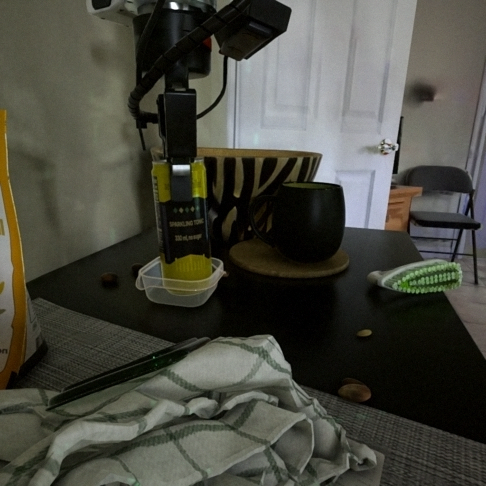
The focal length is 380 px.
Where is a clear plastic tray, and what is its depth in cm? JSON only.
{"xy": [159, 285], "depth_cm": 39.7}
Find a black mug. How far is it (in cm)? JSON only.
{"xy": [301, 226], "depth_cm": 49.7}
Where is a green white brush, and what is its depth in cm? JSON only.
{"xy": [412, 278], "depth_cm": 45.4}
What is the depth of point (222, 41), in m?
0.42
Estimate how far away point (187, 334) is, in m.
0.36
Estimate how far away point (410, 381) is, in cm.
29.8
